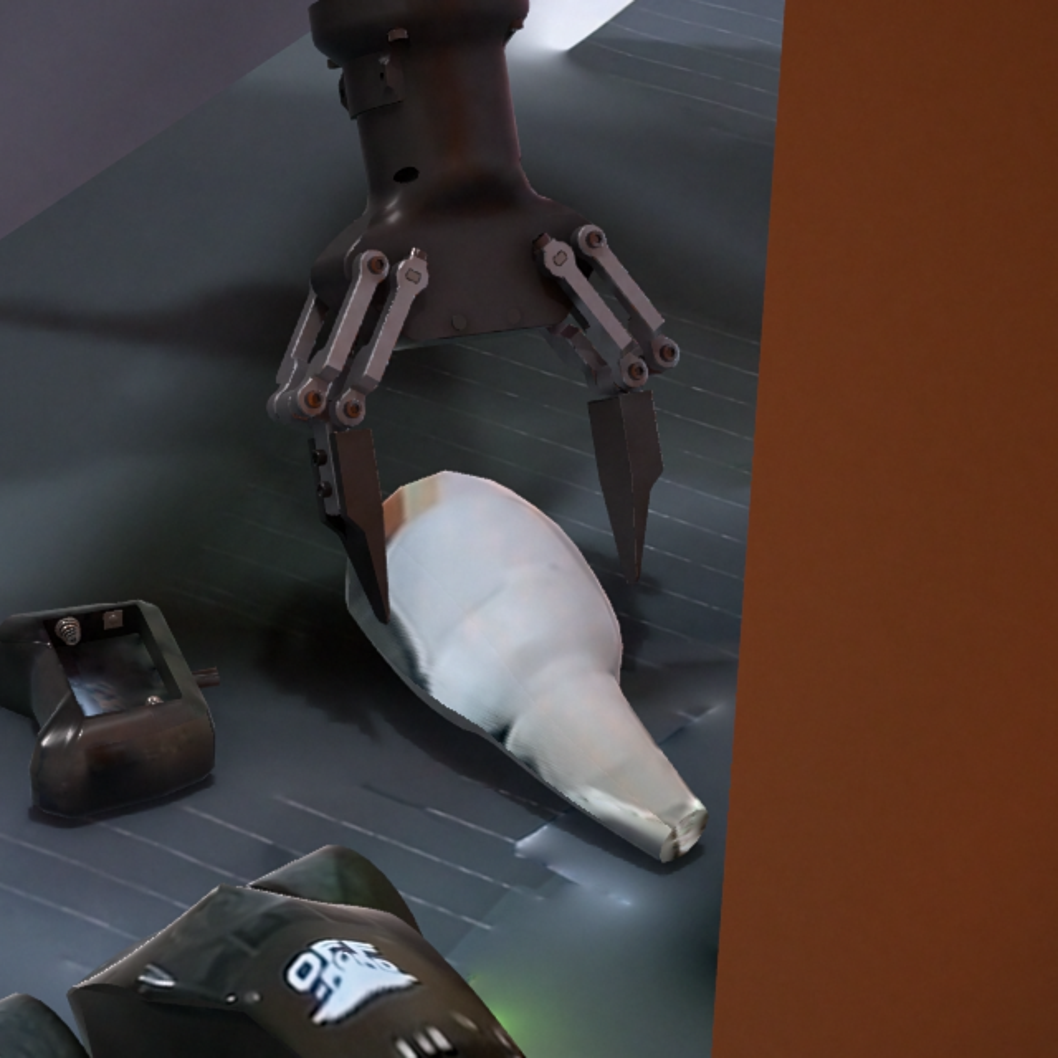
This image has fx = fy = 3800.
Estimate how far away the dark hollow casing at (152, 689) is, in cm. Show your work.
Real span ≈ 6.0 cm
Opposite edges: (33, 719), (217, 673)
Apparent span = sqrt((217 - 33)^2 + (719 - 673)^2) = 190 px
Distance = focal length * real span / apparent span = 3800 * 6.0 / 190 = 120.0 cm
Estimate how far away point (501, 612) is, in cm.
115.9
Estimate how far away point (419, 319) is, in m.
1.17
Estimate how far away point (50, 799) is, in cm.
116.1
